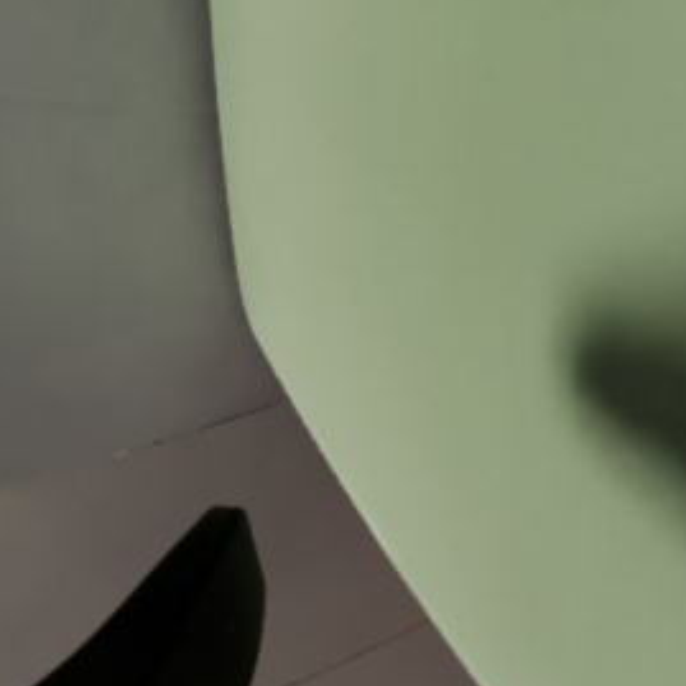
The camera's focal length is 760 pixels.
Operator: From the camera's point of view, is the green tray near 679,146 more than 5 centimetres away?
Robot: yes
Operator: What distance separates the surface at 577,261 from the camera? Use a full sentence.
Robot: The camera's distance to the surface at 577,261 comes out to 11.2 centimetres.
Operator: Estimate the camera's range to the surface at 485,610. Use a full sentence.
Robot: The distance between the lens and the surface at 485,610 is 19.4 centimetres.
Operator: Compared with the surface at 263,235, is the surface at 371,388 farther from the camera?
Robot: no
